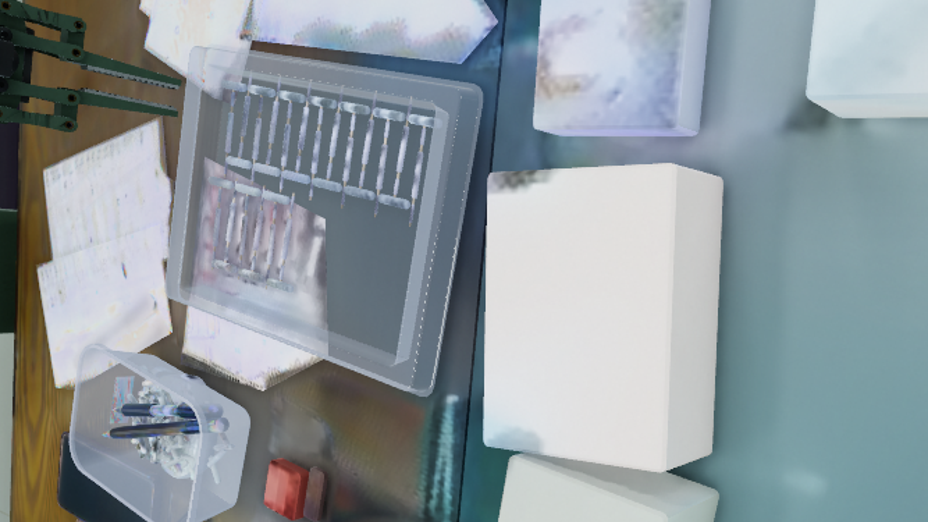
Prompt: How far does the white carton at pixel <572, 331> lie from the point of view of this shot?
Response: 52.2 cm.

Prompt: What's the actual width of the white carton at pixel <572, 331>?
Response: 14.2 cm.

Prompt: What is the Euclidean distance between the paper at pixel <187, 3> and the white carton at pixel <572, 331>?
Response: 52.5 cm.

